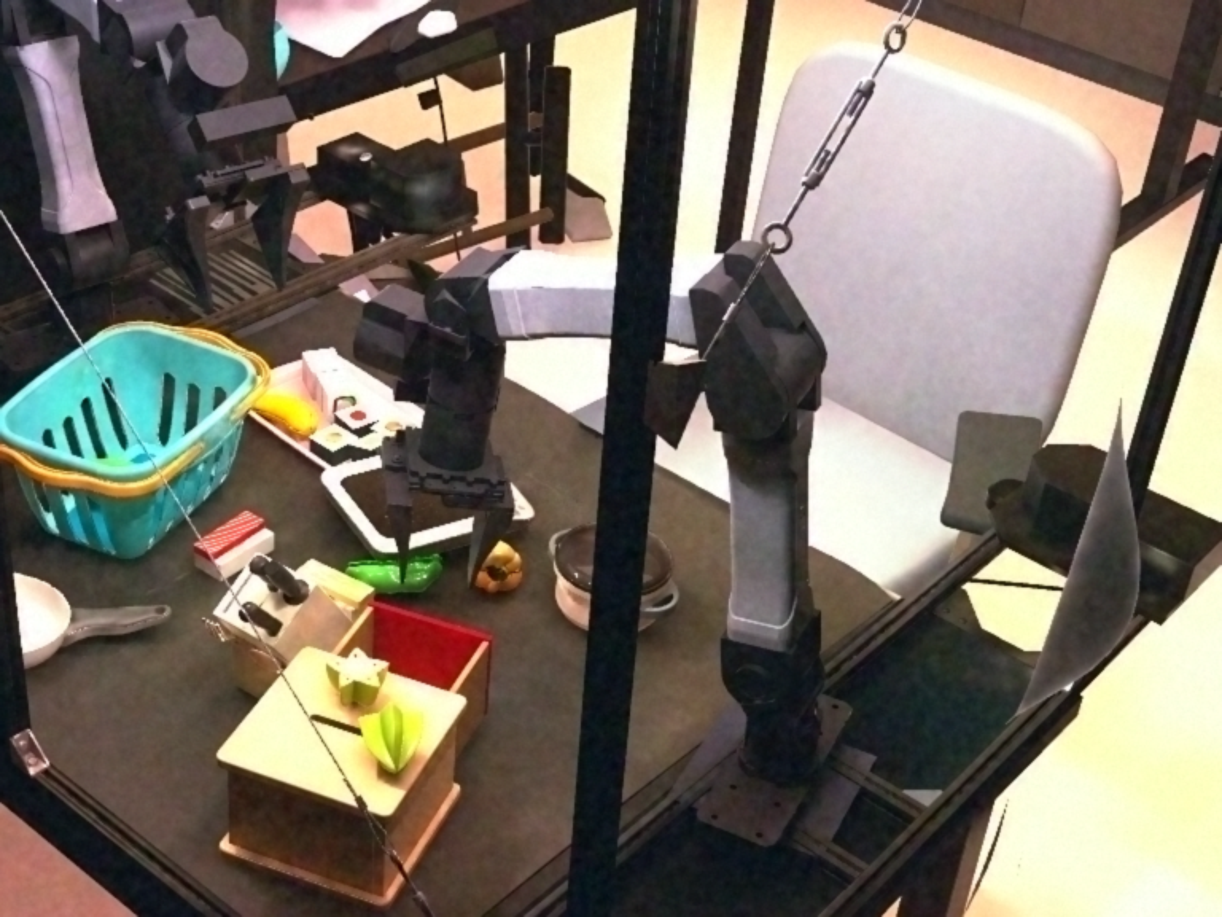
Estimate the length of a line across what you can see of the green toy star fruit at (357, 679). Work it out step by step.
Actual span ≈ 4.8 cm
Opposite edges: (326, 664), (378, 690)
Span in the image = √((378 − 326)² + (690 − 664)²) = 58 px
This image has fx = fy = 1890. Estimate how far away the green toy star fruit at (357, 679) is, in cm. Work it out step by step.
Depth = focal length × actual span / span in the image = 1890 × 4.8 / 58 = 156.4 cm
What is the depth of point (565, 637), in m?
1.774
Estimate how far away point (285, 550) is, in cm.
184.7
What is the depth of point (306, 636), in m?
1.614
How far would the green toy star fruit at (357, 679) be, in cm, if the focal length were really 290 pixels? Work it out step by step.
Depth = focal length × actual span / span in the image = 290 × 4.8 / 58 = 24.0 cm
